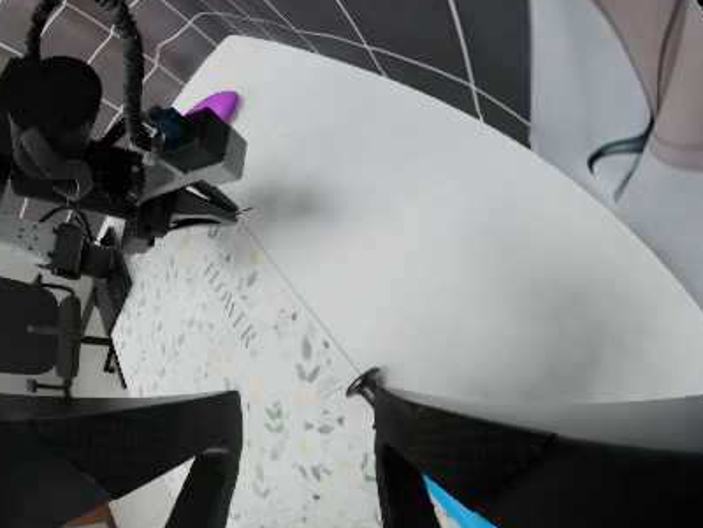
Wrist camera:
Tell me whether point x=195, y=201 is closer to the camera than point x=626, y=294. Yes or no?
no
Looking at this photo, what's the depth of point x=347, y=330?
around 27.3 centimeters
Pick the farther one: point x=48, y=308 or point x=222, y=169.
point x=48, y=308
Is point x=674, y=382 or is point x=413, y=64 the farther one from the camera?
point x=413, y=64
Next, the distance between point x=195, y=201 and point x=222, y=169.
around 7.4 centimeters
